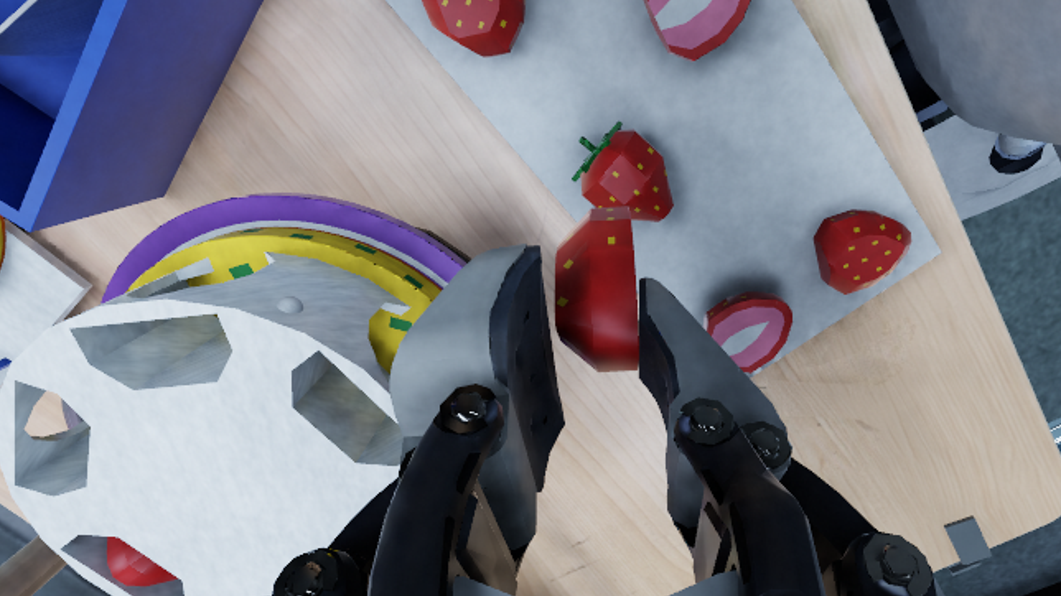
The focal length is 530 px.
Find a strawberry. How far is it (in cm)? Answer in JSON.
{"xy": [605, 326], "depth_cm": 11.4}
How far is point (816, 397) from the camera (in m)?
0.320
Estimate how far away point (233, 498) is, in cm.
17.0
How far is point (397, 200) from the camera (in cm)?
27.3
